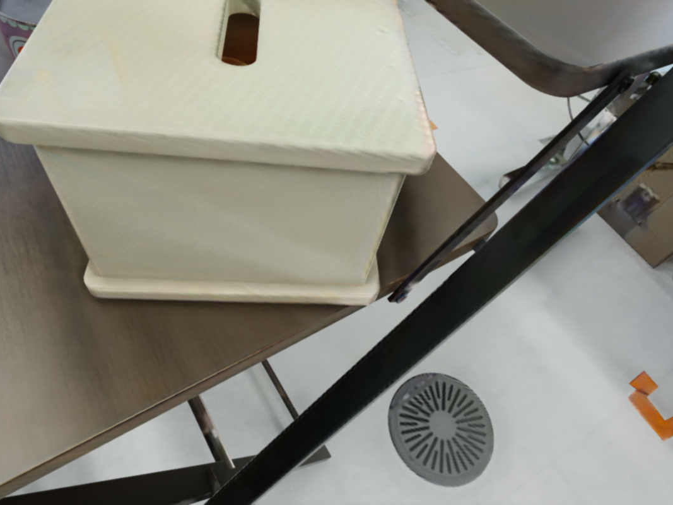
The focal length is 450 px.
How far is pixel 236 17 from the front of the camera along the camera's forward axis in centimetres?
24.4

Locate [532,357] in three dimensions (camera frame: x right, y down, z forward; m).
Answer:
(0.469, 0.252, 1.064)

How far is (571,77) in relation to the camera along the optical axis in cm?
19.3

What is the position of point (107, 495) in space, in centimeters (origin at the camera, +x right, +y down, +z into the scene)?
(-16.5, 17.5, 33.0)

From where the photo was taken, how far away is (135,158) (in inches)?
6.52

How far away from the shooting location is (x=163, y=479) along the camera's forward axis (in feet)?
1.294

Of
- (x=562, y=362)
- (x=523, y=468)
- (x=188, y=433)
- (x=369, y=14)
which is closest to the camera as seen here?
(x=369, y=14)

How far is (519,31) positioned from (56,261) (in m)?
0.253

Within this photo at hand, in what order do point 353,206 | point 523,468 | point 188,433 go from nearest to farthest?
point 353,206, point 188,433, point 523,468

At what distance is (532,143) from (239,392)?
1276 millimetres

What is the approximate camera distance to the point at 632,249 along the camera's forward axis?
4.368 ft

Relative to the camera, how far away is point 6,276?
9.06 inches

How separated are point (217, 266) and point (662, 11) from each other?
0.281 meters

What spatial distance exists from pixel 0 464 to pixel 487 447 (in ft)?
3.027

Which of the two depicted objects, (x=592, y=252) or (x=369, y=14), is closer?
(x=369, y=14)

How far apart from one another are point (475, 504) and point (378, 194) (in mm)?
880

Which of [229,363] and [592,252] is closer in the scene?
[229,363]

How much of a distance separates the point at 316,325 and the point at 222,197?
94 millimetres

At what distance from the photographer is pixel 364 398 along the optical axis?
348 millimetres

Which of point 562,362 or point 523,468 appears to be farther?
point 562,362

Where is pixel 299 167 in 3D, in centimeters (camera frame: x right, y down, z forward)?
(-1.4, -3.2, 17.3)

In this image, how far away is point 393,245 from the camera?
0.281 metres

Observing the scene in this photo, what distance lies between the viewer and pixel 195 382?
0.214m
